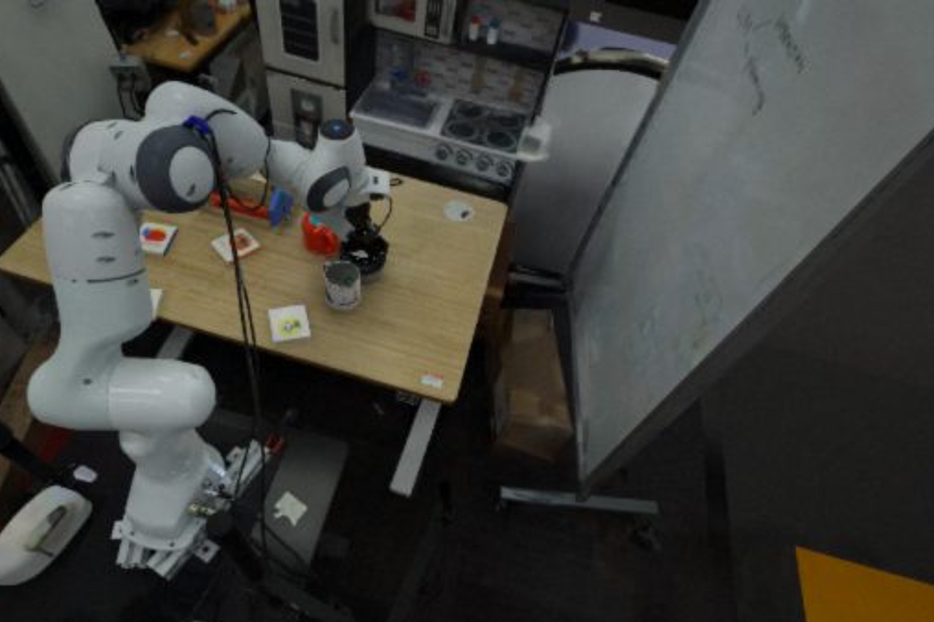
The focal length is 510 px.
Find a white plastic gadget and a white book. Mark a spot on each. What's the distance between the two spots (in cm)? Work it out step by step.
White plastic gadget: at (34, 552), depth: about 91.9 cm
White book: at (284, 322), depth: about 125.5 cm
Offset across the image: about 58.0 cm
Depth offset = 125.5 - 91.9 = 33.6 cm
Distance = sqrt(offset across the image^2 + depth offset^2) = sqrt(58.0^2 + 33.6^2) = 67.0 cm
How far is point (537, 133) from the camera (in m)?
1.731
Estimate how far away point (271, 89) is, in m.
1.701
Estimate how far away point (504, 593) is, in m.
1.736
